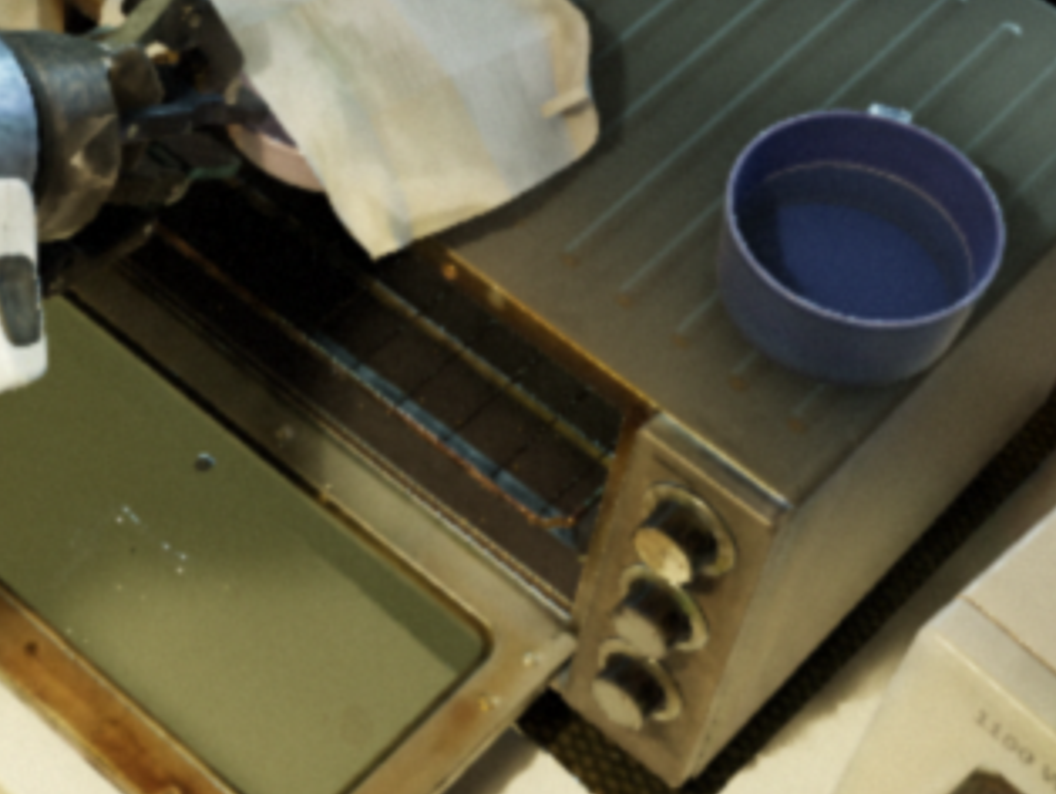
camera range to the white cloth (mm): 989
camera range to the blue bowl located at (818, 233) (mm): 1009
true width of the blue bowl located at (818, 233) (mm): 108
